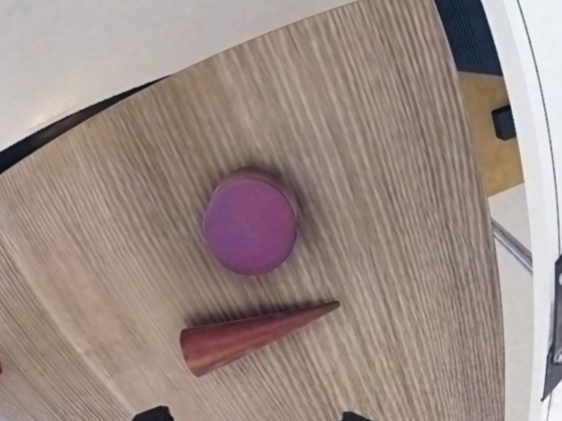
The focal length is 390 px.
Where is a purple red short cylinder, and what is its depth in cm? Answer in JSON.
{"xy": [246, 234], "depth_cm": 14.6}
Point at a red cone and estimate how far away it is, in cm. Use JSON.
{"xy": [201, 358], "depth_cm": 16.4}
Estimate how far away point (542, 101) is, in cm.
15.0
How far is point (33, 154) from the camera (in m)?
0.152
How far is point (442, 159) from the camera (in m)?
0.152
